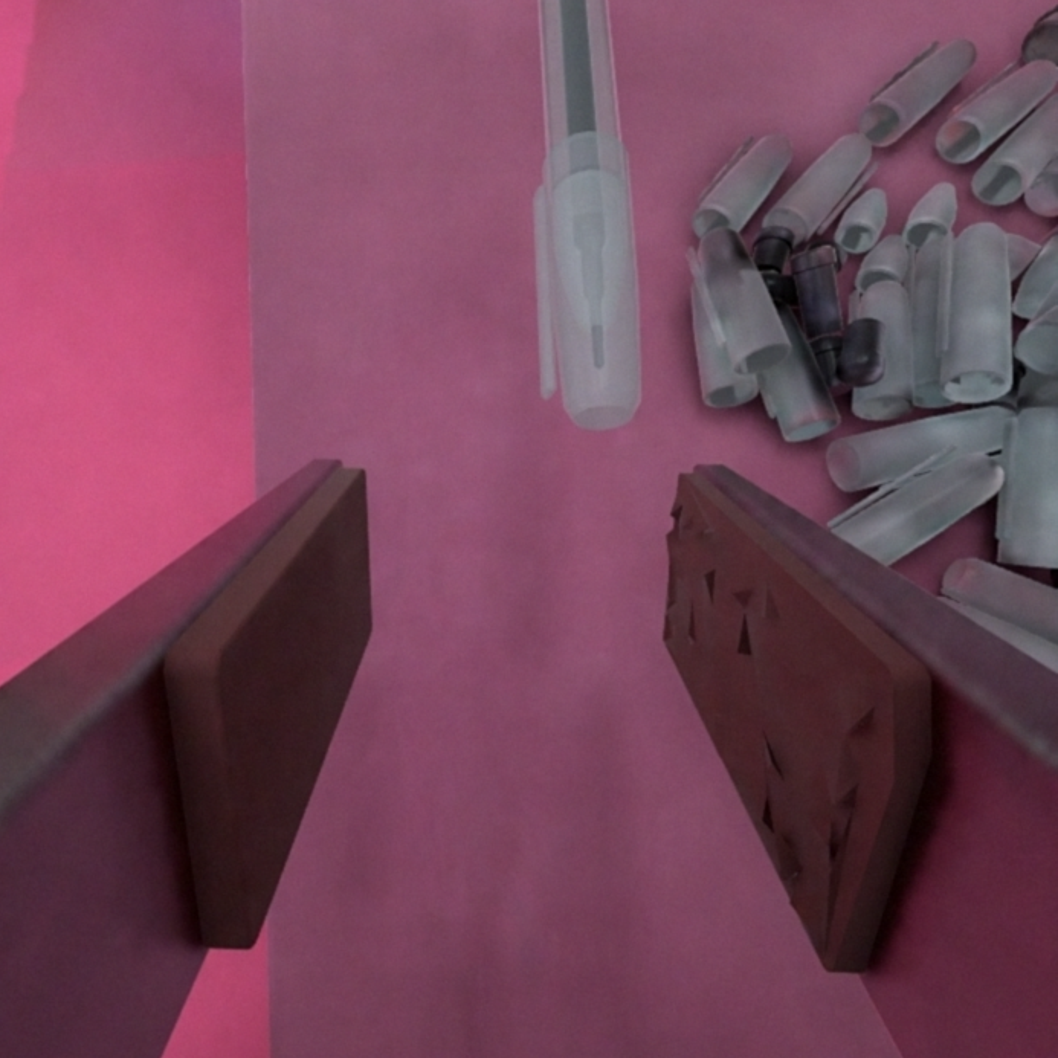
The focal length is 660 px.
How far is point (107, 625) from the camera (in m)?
0.037
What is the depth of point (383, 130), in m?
0.169
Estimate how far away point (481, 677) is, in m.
0.126
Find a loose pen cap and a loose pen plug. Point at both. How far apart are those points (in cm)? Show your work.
Loose pen cap: pixel (759, 164), depth ≈ 14.8 cm
Loose pen plug: pixel (767, 238), depth ≈ 14.6 cm
Gap across the image ≈ 1.8 cm
Depth gap = 14.8 - 14.6 = 0.2 cm
Total distance = √(gap across the image² + depth gap²) = √(1.8² + 0.2²) = 1.8 cm
